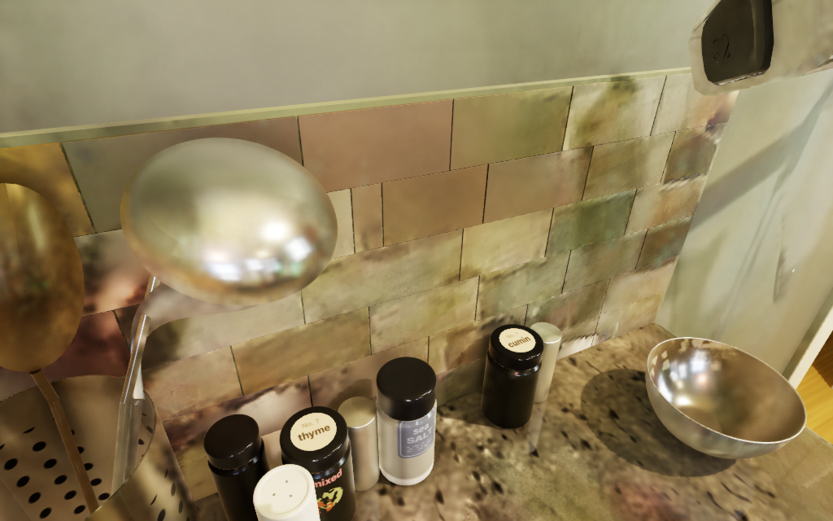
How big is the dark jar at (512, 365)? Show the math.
True size: about 9.8 cm
Edges: (500, 427), (521, 324)
Size in the image = sqrt((521 - 500)^2 + (427 - 324)^2) = 105 px
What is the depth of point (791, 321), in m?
0.824
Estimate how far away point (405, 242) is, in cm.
34.5
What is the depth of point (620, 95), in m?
0.370
